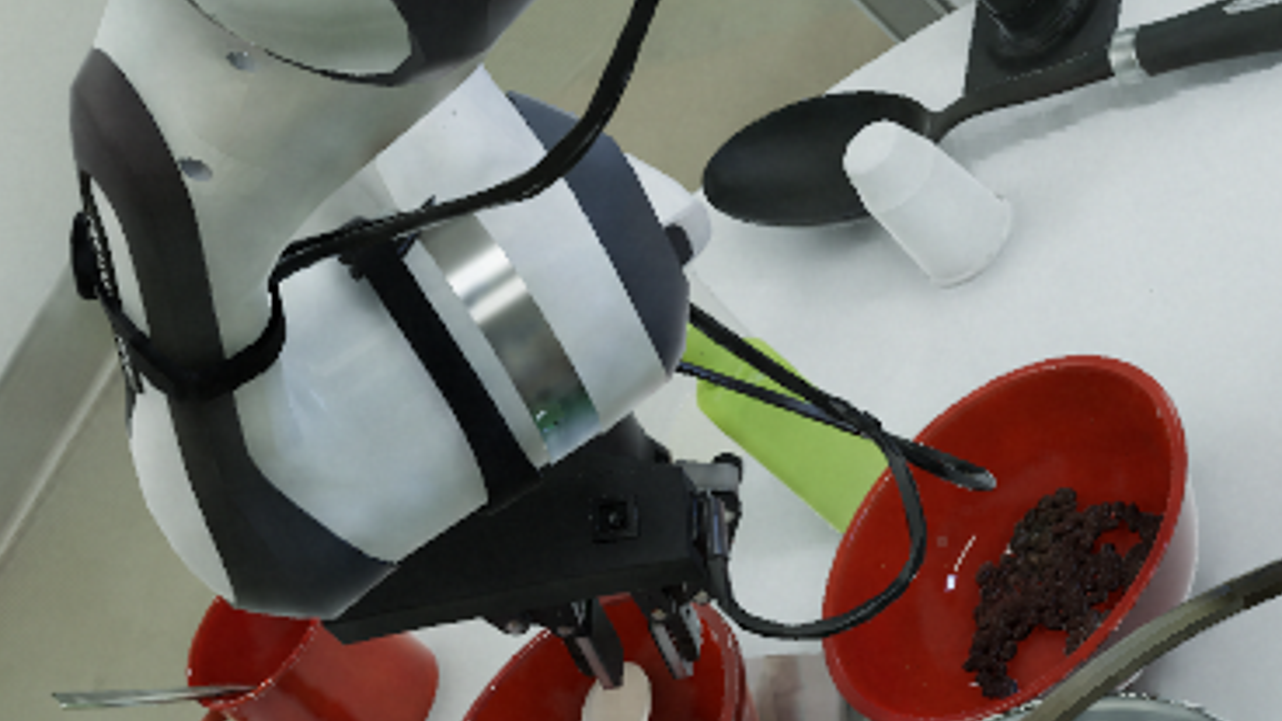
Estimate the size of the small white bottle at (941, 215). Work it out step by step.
True span: about 7.9 cm
Edges: (858, 132), (990, 264)
Span in the image = sqrt((990 - 858)^2 + (264 - 132)^2) = 187 px
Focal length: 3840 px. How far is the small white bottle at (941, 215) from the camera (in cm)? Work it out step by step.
Depth = focal length * true span / span in the image = 3840 * 7.9 / 187 = 162.2 cm
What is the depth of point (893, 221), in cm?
159.4
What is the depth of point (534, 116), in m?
1.22
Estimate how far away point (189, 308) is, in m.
1.07
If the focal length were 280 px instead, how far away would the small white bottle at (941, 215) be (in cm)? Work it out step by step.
Depth = focal length * true span / span in the image = 280 * 7.9 / 187 = 11.8 cm
